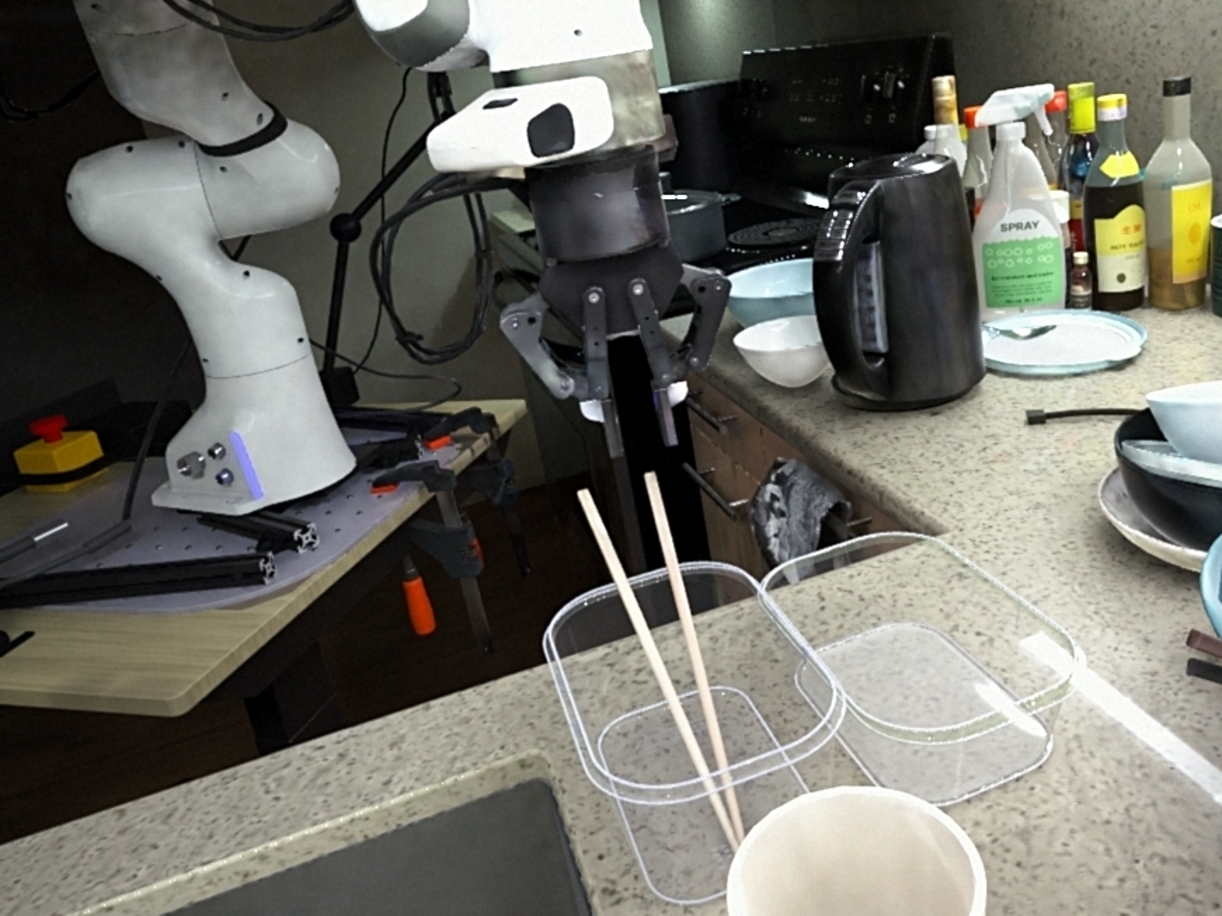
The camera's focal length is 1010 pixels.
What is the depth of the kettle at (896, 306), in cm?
98.5
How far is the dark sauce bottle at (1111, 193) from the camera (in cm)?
117.8
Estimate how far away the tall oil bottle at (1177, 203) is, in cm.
114.1
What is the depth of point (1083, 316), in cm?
118.1
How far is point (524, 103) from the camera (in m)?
0.498
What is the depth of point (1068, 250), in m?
1.248
